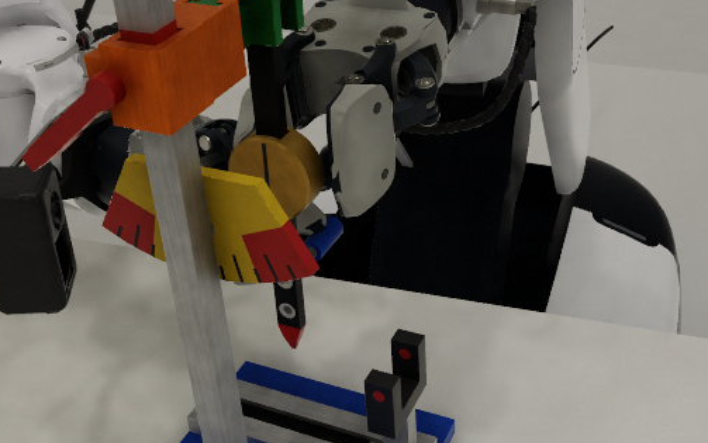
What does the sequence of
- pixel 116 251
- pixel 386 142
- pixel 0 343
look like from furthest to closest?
pixel 116 251 → pixel 0 343 → pixel 386 142

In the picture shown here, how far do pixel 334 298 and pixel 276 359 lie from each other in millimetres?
66

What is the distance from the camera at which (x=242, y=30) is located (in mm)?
369

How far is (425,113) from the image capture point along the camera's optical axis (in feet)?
1.48

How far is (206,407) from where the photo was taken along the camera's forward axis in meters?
0.41

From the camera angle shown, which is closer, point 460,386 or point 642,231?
point 460,386

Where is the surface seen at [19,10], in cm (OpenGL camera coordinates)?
(-21.2, 13.4, -61.1)

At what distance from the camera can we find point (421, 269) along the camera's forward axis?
1.28 metres

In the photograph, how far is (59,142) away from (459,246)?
3.138 feet

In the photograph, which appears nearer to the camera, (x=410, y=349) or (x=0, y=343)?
(x=410, y=349)

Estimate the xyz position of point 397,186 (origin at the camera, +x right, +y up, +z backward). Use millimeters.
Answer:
(57, 46, -1269)

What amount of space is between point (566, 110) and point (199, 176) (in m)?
0.71

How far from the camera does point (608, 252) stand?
4.102 ft

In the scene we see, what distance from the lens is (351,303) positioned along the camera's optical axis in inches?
24.70

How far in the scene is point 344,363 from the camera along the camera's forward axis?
579 mm

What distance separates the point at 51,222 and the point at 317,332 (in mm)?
209

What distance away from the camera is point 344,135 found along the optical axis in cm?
40.7
